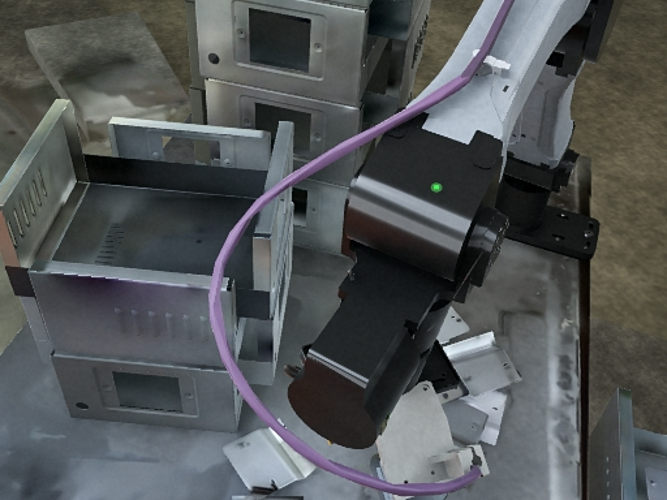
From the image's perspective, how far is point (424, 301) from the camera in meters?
0.398

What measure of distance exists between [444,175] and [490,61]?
3.02 inches

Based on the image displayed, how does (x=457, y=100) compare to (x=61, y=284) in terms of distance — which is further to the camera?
(x=61, y=284)

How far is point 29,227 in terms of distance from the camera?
598 mm

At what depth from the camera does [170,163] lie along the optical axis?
670 mm

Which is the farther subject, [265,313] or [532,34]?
[265,313]

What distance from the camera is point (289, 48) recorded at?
72.1 centimetres

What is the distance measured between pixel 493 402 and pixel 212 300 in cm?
39.8

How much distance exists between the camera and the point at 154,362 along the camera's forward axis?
588mm

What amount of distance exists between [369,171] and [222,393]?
0.299m

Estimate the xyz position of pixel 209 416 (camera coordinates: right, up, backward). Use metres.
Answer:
(-0.110, -0.147, -0.632)

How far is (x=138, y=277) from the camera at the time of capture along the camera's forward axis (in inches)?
20.72

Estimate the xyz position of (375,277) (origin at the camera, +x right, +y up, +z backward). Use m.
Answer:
(0.024, -0.016, -0.409)

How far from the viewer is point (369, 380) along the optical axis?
36.3 cm

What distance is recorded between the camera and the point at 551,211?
88.6 cm

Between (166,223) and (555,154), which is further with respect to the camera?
(555,154)

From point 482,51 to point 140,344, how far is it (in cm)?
35.0
